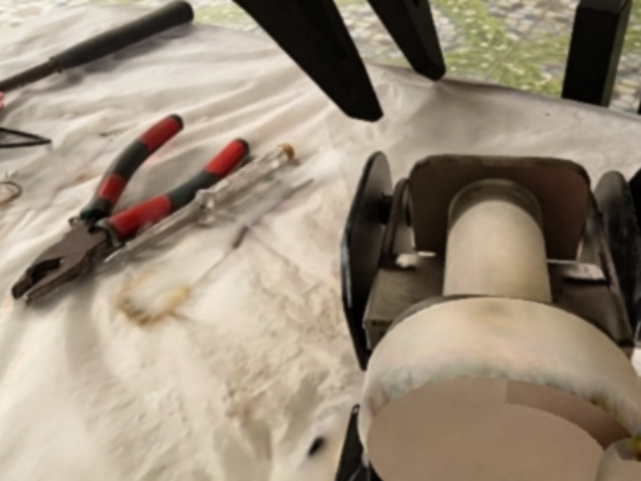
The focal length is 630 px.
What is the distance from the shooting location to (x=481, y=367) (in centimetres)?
6.7

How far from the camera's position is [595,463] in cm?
7.1

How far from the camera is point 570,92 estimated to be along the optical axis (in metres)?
0.761

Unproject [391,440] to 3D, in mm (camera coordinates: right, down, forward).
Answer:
(9, 24, 77)

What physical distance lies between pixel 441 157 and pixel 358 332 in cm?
4.4

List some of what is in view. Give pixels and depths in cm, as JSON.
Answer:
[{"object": "black handled hammer", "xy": [105, 43], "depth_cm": 55.2}]

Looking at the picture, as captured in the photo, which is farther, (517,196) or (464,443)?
(517,196)

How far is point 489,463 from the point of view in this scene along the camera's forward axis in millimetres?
76

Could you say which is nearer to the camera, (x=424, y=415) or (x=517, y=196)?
(x=424, y=415)

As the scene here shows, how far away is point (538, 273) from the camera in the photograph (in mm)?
91

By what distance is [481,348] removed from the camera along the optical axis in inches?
2.67

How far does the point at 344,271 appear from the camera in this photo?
123 millimetres

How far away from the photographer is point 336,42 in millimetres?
146

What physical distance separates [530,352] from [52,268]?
13.43 inches

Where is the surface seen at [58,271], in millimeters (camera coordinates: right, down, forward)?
(-139, 15, 352)

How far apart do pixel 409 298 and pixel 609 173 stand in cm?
6.2

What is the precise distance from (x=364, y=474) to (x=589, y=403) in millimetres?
209
